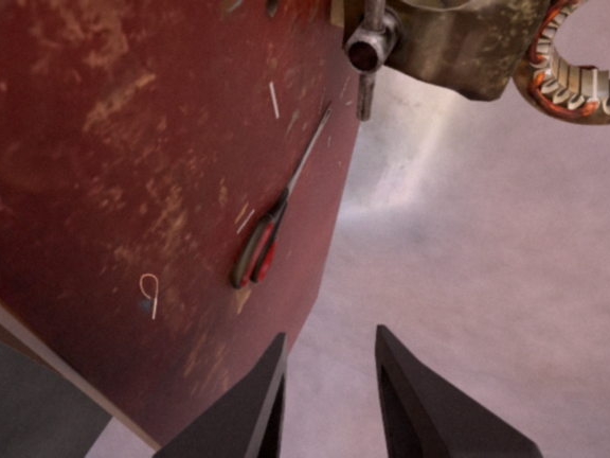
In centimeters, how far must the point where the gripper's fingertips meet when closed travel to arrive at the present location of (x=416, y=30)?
23.0

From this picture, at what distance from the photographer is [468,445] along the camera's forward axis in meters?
0.080

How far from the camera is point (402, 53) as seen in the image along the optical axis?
0.298m

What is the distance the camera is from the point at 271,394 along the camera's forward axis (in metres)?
0.116

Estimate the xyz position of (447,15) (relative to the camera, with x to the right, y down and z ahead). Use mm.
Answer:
(95, -142, 267)

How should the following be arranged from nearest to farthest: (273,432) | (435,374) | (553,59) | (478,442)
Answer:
(478,442) < (435,374) < (273,432) < (553,59)

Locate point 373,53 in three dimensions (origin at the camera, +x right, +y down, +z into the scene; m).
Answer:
(0.045, -0.117, 0.269)

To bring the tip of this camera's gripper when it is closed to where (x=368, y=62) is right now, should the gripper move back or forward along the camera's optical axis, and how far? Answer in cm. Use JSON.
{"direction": "forward", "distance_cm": 12.0}

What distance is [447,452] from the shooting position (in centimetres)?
7.9

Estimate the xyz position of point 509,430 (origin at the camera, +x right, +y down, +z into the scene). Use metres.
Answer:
(0.043, 0.042, 0.084)

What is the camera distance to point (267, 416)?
11.0 cm

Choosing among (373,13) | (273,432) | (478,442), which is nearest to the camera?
(478,442)

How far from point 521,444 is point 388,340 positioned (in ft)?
0.188

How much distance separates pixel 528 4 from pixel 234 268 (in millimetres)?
301

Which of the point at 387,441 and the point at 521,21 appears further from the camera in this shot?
the point at 521,21

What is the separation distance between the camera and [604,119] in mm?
338

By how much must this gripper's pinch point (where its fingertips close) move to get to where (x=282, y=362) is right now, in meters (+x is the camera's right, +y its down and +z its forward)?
(-0.018, 0.002, -0.019)

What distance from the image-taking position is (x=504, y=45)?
28.4cm

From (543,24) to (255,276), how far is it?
0.329 meters

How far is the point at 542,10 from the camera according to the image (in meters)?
0.269

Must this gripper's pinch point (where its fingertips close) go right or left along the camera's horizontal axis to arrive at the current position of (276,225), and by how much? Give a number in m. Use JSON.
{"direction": "left", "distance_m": 0.039}

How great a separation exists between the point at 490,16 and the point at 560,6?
2.34 inches

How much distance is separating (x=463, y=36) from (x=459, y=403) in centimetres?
25.9

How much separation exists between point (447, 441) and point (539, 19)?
29.9cm

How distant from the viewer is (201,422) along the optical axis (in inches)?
3.73

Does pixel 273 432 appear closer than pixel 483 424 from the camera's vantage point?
No
